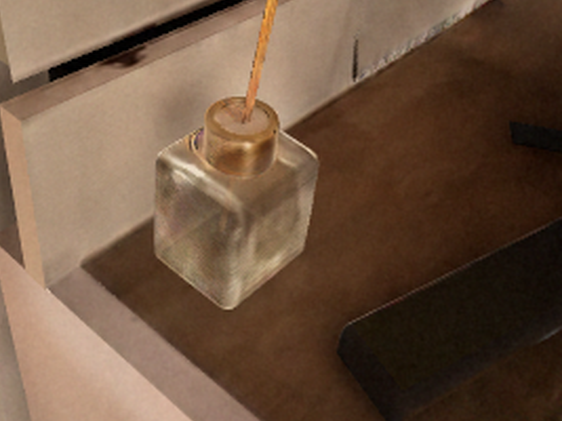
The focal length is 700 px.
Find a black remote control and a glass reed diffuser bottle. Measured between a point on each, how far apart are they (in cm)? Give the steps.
Black remote control: pixel (470, 339), depth ≈ 29.9 cm
Glass reed diffuser bottle: pixel (232, 211), depth ≈ 27.8 cm
Difference across the image ≈ 11.5 cm
Depth difference = 29.9 - 27.8 = 2.1 cm
Straight-line distance = √(difference across the image² + depth difference²) = √(11.5² + 2.1²) = 11.7 cm
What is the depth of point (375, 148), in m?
0.423
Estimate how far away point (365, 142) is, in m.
0.427
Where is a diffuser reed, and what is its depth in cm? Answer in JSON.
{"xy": [272, 1], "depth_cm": 24.5}
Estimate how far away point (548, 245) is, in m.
0.351
